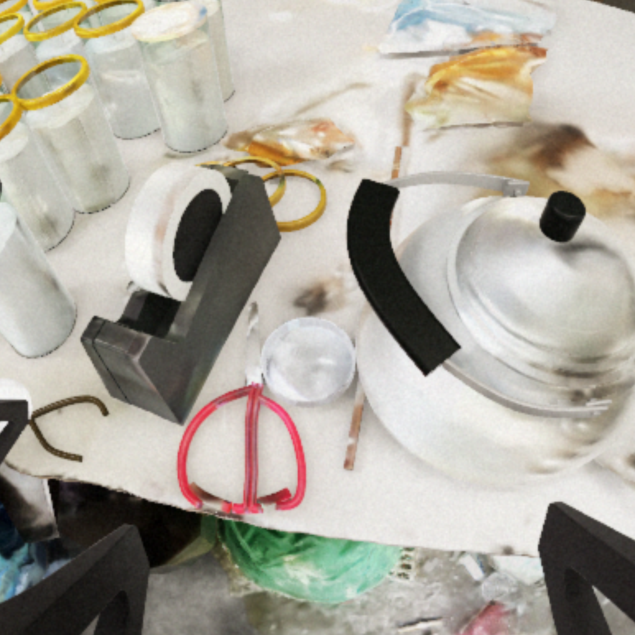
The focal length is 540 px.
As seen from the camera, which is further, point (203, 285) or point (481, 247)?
point (203, 285)

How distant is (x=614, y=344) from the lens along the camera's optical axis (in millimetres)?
244

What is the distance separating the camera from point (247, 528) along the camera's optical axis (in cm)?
85.1

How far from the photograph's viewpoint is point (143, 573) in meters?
0.105

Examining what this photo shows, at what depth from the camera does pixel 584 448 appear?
0.269 metres

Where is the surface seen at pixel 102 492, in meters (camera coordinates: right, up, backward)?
(-0.405, -0.320, -0.908)

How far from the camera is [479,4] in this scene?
0.631 metres

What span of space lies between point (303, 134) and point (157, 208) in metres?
0.241

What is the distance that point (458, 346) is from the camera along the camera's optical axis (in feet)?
0.849

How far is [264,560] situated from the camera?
852 mm

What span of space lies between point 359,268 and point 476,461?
0.436 feet

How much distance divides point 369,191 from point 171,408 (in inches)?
7.73

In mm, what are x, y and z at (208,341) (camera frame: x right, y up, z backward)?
(-80, -17, -386)

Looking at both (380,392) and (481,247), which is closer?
(481,247)

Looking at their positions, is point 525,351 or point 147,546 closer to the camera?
point 525,351

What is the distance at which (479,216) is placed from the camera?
0.991 feet

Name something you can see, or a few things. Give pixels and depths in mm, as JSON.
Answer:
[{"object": "metal kettle", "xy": [487, 425], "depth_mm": 270}, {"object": "candle jar", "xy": [74, 111], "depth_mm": 402}, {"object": "white tape roll", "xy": [165, 264], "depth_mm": 324}, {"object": "black desktop tape dispenser", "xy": [173, 372], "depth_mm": 351}]

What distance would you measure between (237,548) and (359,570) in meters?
0.226
